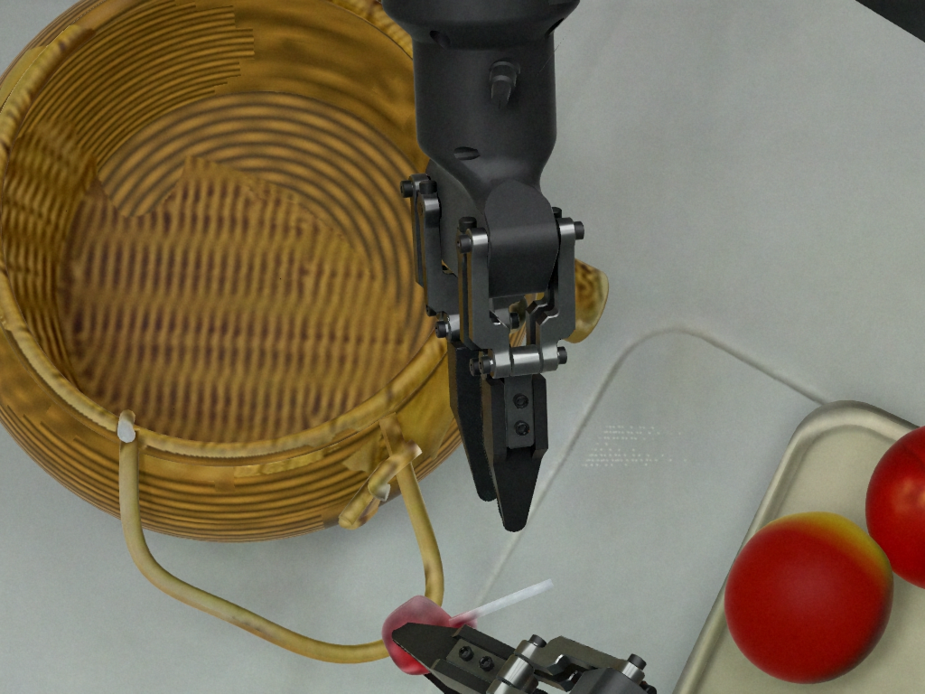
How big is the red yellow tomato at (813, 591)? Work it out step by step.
True span ≈ 7.1 cm
Edges: (747, 658), (869, 536)
Span in the image = √((869 - 747)² + (658 - 536)²) = 173 px
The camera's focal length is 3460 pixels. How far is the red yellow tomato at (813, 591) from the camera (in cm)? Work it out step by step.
Depth = focal length · true span / span in the image = 3460 · 7.1 / 173 = 142.0 cm
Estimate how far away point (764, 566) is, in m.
1.404
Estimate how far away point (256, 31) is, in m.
1.480
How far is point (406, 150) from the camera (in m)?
1.498
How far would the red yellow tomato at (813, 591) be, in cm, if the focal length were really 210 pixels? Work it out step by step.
Depth = focal length · true span / span in the image = 210 · 7.1 / 173 = 8.6 cm
